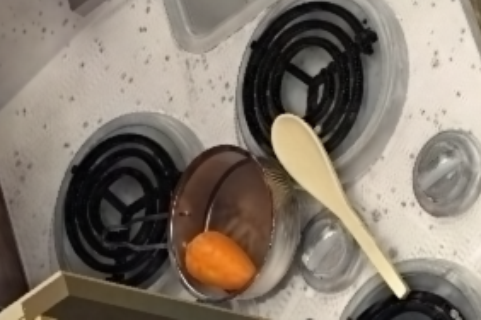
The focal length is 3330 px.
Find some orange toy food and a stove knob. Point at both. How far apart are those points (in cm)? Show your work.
Orange toy food: pixel (234, 262), depth ≈ 205.0 cm
Stove knob: pixel (446, 177), depth ≈ 198.5 cm
Gap in the image plane ≈ 13.9 cm
Depth gap = 205.0 - 198.5 = 6.5 cm
Total distance = √(gap in the image plane² + depth gap²) = √(13.9² + 6.5²) = 15.3 cm
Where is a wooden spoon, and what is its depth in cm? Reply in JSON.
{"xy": [306, 169], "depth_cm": 204.5}
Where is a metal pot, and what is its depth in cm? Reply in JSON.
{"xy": [203, 193], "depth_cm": 210.1}
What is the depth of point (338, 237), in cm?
202.7
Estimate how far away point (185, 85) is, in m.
2.158
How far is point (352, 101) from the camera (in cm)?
203.8
